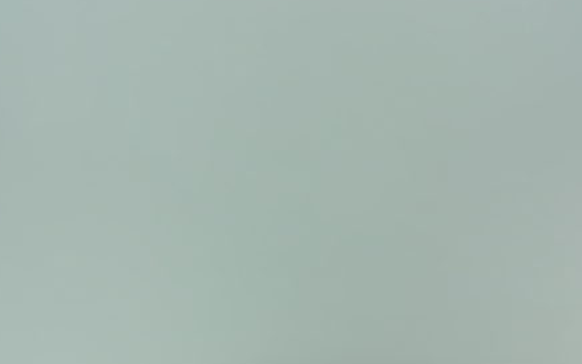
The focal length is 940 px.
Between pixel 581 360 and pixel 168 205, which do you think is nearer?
pixel 581 360

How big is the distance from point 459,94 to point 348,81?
3.5cm

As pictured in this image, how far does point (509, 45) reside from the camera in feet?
1.01

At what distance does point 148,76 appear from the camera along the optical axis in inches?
11.88

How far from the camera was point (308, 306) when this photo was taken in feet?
0.83

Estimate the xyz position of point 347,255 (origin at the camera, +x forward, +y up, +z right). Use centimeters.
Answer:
(26.3, -2.1, 1.6)

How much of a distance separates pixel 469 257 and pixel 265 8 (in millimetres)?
114

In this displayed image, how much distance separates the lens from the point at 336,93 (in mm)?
297

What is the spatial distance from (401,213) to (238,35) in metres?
0.09

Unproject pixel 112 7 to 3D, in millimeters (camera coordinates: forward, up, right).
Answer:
(320, 59, -60)

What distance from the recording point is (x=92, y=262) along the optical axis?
262 millimetres

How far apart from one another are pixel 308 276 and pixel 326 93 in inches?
2.61

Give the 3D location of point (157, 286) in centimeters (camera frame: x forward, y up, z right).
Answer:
(25.8, -2.9, -3.7)

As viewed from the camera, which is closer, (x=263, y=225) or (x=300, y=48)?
(x=263, y=225)

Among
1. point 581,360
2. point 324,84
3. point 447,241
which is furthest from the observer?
point 324,84

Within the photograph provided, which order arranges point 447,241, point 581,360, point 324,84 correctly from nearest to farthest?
point 581,360, point 447,241, point 324,84

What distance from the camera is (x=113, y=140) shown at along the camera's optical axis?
0.942ft

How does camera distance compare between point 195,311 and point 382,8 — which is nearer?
point 195,311

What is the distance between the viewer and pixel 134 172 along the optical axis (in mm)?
280

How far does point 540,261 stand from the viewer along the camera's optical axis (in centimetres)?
26.2

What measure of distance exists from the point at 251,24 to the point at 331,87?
0.04 meters

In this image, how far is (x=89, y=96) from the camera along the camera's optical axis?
0.30 m

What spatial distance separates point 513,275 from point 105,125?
0.427 ft
